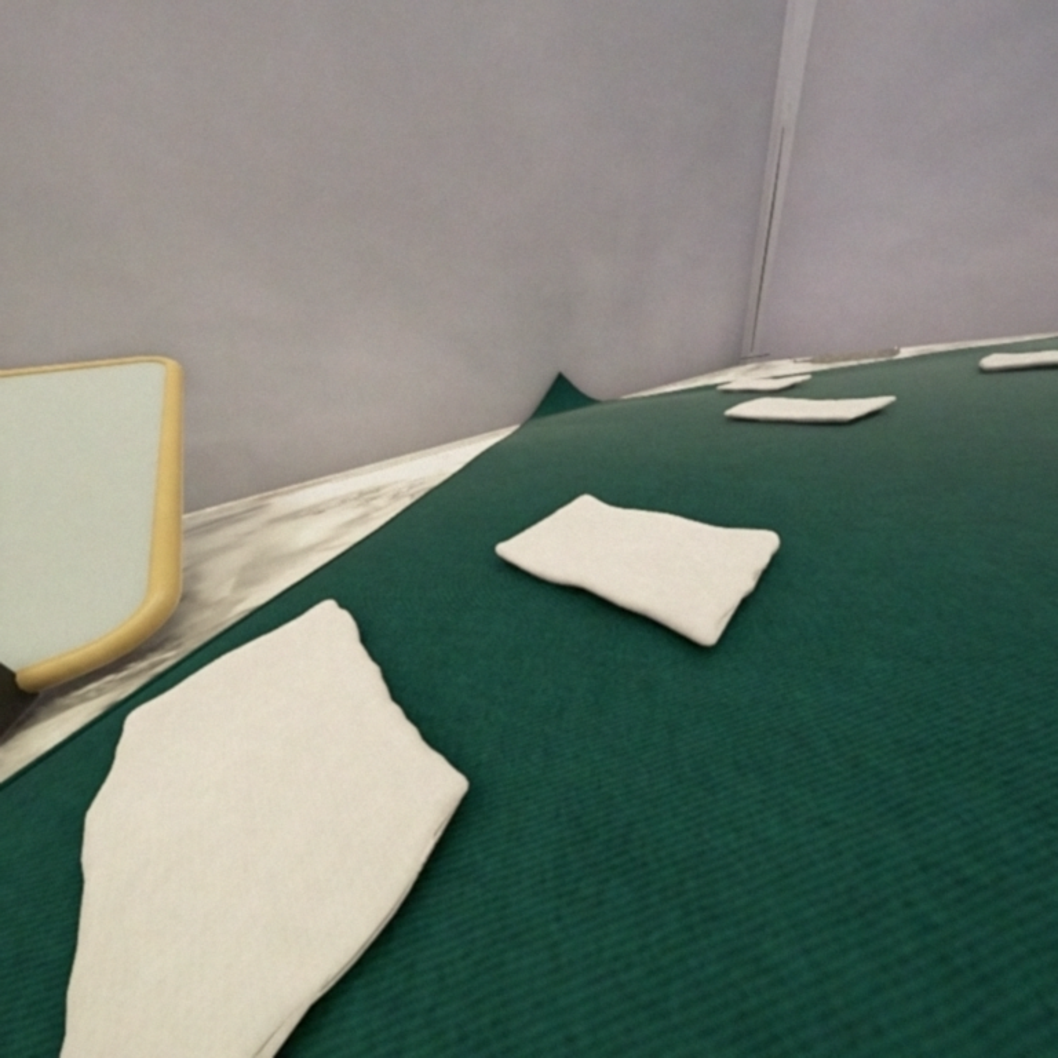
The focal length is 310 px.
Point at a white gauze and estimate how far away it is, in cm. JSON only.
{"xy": [697, 604], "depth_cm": 6.8}
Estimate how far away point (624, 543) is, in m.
0.095
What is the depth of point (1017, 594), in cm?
6.5
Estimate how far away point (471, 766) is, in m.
0.053
